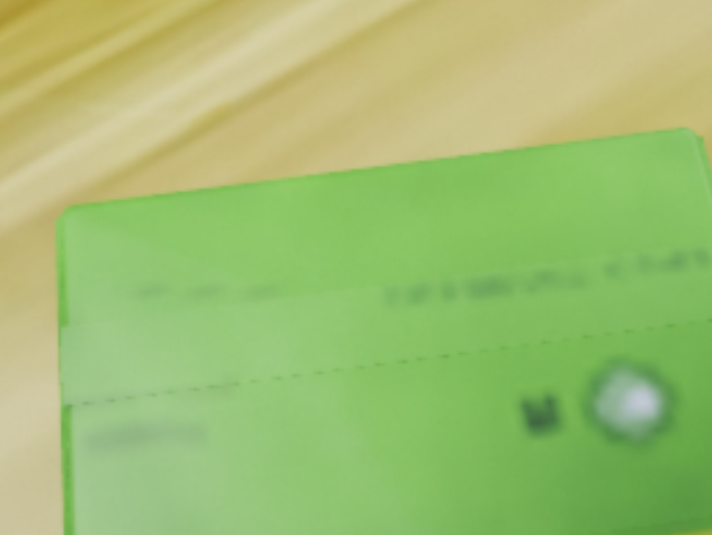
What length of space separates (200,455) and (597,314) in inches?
1.48

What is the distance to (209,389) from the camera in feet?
0.279

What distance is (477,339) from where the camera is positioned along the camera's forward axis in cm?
8.6

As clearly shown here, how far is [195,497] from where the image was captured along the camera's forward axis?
0.268 ft

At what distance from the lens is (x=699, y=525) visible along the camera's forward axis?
0.080 m

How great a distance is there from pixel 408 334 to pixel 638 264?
2.2 centimetres

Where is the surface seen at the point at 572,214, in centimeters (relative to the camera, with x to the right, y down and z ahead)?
(2.0, -0.5, 9.1)

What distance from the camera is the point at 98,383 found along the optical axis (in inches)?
3.36

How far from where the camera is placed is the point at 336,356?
86 millimetres

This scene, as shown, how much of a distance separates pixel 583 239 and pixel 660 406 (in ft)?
0.055

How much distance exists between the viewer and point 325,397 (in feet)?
0.278

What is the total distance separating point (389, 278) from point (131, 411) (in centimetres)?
2.6

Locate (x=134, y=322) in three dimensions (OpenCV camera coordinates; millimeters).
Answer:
(-20, 5, 87)

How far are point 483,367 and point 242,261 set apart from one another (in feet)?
0.080

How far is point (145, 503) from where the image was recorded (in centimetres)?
8.2

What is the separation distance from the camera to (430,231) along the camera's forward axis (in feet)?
0.297

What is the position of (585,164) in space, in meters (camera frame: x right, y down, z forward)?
(0.022, -0.010, 0.093)

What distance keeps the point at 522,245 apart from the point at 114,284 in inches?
1.50
